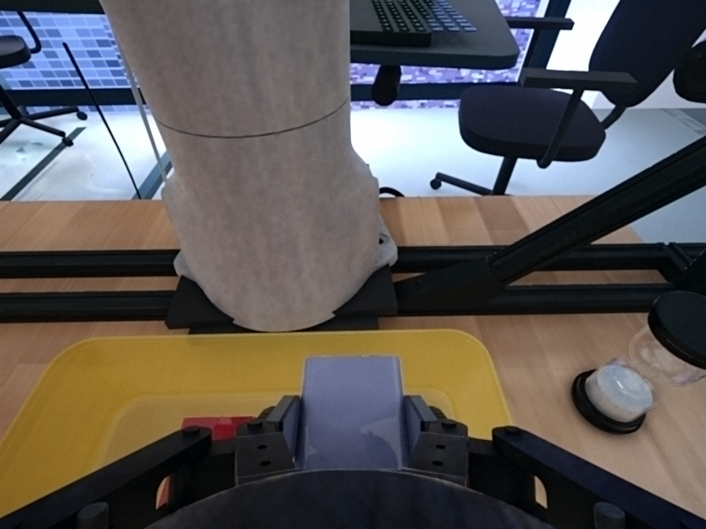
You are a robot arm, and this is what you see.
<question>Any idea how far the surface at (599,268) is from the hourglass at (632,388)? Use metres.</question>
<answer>0.160 meters</answer>
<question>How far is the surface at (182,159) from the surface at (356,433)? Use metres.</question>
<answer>0.156 meters</answer>
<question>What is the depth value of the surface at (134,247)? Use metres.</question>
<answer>0.365 meters</answer>
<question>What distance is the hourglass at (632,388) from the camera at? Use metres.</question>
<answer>0.216 meters</answer>
